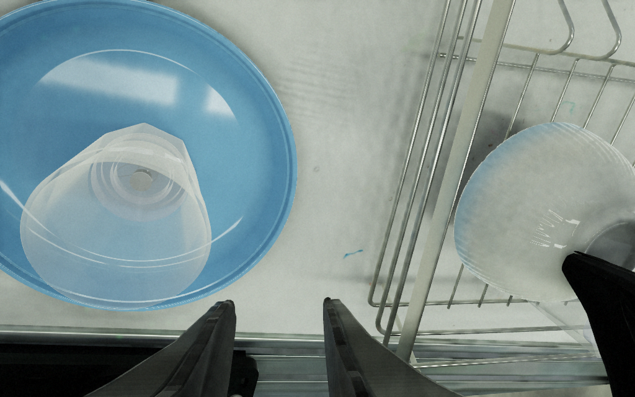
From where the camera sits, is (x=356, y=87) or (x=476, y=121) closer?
(x=476, y=121)

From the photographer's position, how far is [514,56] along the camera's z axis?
30.2 cm

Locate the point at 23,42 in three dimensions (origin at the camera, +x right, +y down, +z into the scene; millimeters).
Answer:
(-150, -80, 224)

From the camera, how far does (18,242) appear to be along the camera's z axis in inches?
10.64

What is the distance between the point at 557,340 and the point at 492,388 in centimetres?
8.3

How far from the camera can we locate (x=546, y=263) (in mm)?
242

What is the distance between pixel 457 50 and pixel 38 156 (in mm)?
271

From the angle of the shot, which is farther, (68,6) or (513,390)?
(513,390)

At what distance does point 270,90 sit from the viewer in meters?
0.247

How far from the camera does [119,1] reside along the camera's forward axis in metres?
0.213

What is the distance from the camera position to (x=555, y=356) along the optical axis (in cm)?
33.1

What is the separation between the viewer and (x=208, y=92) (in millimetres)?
264

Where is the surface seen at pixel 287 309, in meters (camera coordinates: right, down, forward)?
(-0.025, 0.090, 0.358)

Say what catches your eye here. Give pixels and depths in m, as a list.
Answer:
- metal wire dish rack [467, 120]: 0.196 m
- clear cup [128, 219]: 0.267 m

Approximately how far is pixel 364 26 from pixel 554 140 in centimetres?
13.1

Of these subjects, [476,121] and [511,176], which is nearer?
[476,121]

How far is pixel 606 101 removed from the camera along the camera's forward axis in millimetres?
334

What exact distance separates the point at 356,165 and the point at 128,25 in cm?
16.6
